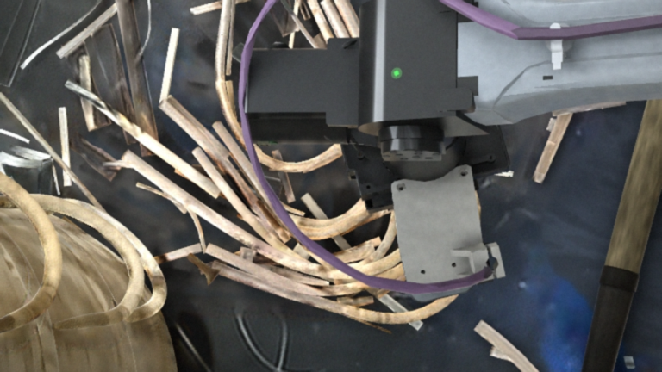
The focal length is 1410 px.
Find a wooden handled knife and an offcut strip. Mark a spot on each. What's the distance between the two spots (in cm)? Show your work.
Wooden handled knife: pixel (646, 189), depth: about 104.1 cm
Offcut strip: pixel (540, 170), depth: about 107.3 cm
Gap in the image plane: about 7.5 cm
Depth gap = 107.3 - 104.1 = 3.2 cm
Distance = sqrt(gap in the image plane^2 + depth gap^2) = sqrt(7.5^2 + 3.2^2) = 8.2 cm
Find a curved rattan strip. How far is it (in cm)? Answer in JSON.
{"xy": [171, 189], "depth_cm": 101.3}
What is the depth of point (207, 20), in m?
1.112
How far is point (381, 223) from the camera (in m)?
1.081
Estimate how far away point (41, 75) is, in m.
1.115
